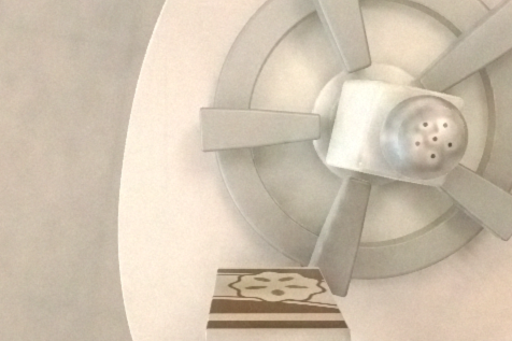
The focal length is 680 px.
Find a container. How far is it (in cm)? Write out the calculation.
Location: (365, 136)
Edge pixels: (391, 178), (410, 86)
Size in pixels = √((410 - 391)² + (178 - 86)²) = 94 px
Real size ≈ 3.0 cm
Distance = focal length · real size / size in pixels = 680 · 3.0 / 94 = 21.7 cm
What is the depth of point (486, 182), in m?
0.269
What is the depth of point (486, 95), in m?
0.284
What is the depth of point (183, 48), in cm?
28.1
